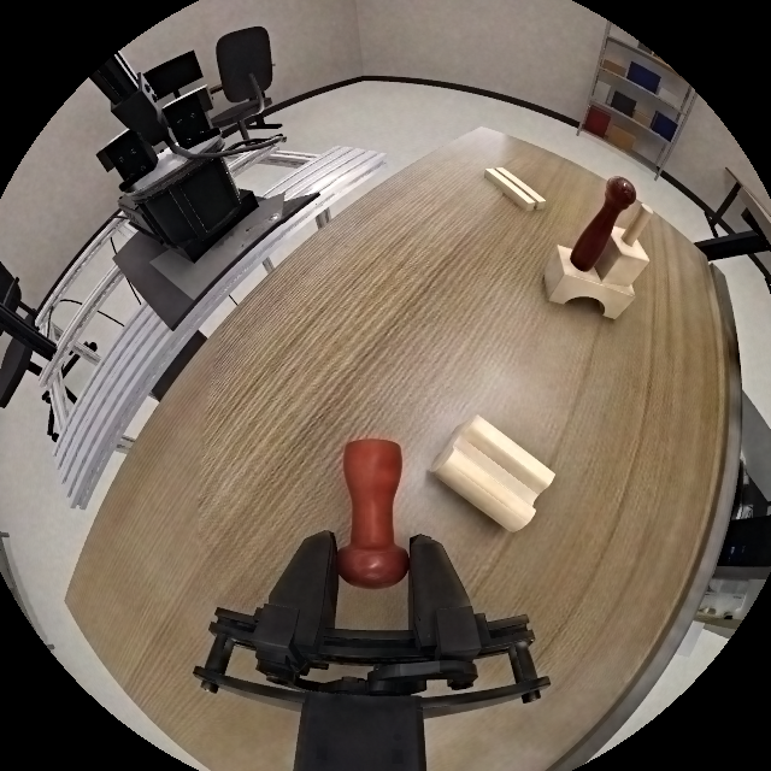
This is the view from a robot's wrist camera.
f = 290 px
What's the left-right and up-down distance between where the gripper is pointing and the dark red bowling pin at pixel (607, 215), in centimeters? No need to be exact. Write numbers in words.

Thirteen centimetres to the right, fifteen centimetres up

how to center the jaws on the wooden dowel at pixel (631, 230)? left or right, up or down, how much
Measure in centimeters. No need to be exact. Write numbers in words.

Sixteen centimetres to the right, fourteen centimetres up

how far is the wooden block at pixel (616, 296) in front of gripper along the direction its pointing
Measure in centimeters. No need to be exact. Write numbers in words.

Nine centimetres

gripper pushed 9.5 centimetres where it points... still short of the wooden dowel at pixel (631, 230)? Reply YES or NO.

NO

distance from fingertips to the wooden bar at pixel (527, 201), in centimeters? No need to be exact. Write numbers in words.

Twenty-nine centimetres

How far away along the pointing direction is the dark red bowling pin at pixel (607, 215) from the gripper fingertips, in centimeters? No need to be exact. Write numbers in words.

Six centimetres

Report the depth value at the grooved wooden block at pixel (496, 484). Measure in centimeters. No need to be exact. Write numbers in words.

Eleven centimetres

